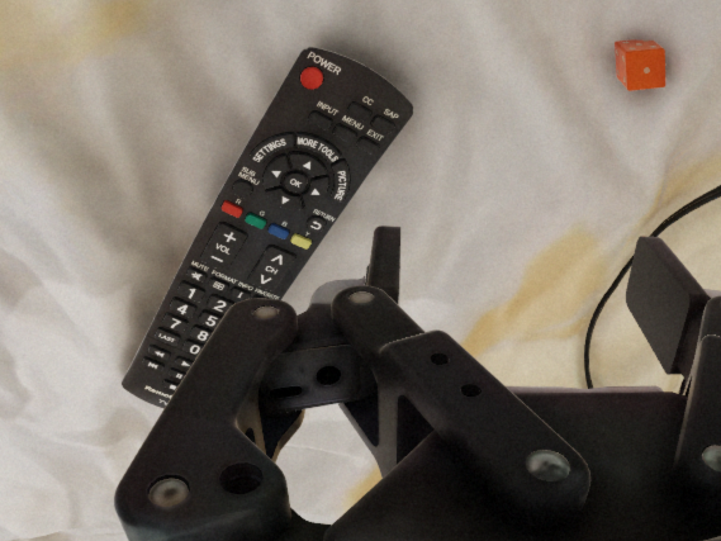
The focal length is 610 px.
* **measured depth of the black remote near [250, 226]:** 241 millimetres
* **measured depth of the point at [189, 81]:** 233 millimetres
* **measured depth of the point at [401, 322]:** 111 millimetres
